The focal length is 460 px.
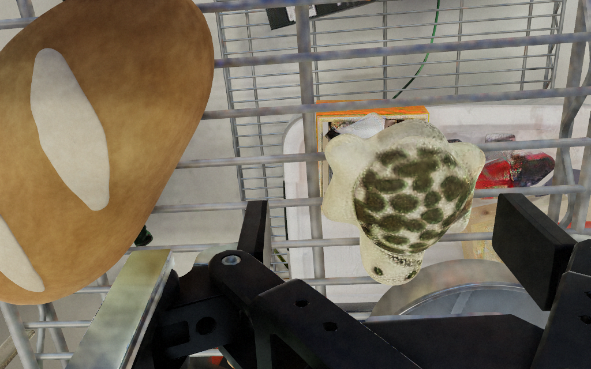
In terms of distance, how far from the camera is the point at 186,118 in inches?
5.93

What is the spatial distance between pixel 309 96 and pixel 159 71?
6.3 centimetres

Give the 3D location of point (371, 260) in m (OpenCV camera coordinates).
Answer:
(0.030, 0.030, 0.181)

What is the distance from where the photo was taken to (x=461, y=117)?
597 millimetres

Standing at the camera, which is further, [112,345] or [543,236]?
[543,236]

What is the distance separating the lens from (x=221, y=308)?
11.4 centimetres

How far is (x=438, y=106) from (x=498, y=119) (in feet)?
0.253

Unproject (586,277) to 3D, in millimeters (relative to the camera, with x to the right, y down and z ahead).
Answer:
(61, 20, 97)

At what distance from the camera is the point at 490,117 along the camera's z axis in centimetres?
59.6

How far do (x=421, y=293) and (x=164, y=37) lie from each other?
132mm

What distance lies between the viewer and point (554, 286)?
0.417 feet

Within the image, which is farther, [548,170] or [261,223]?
[548,170]

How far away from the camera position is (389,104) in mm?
177

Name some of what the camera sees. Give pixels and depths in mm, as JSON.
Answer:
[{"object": "turtle plush", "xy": [388, 172], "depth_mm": 157}]

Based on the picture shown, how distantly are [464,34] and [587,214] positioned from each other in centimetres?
36.5

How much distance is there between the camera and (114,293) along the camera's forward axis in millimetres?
99

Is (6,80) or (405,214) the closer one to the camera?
(6,80)

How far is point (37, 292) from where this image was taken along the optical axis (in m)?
0.169
